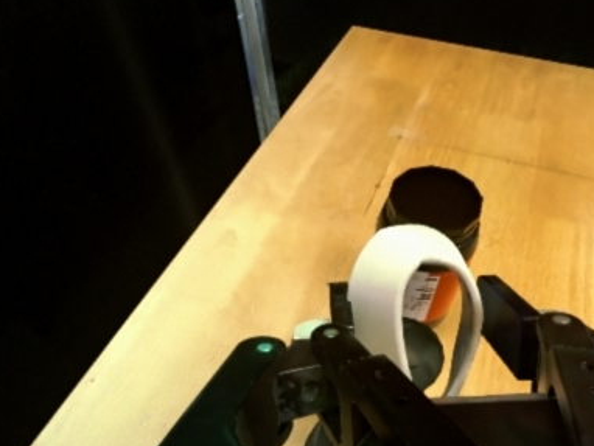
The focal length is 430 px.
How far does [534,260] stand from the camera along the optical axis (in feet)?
1.28

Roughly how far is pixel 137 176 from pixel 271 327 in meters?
0.39

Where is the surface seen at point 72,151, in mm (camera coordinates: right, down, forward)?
(-266, -83, 532)

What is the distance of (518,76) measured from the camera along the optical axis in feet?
1.91

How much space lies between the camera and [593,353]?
0.09m

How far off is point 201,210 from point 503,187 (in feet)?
2.07

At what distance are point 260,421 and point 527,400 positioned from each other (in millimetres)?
59

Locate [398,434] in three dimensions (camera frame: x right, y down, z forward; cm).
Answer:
(1.8, 3.8, 7.4)

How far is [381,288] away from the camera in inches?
5.25

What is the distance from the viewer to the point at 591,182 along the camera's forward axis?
17.69 inches

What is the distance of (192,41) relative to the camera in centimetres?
72.6

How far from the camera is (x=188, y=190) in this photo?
0.86m

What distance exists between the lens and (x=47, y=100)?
19.14 inches

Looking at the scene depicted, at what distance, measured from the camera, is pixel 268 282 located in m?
0.40

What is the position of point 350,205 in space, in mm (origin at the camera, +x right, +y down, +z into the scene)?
(57, -16, 451)

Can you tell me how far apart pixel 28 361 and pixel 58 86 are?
0.34 m

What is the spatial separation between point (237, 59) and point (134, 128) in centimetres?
29.1
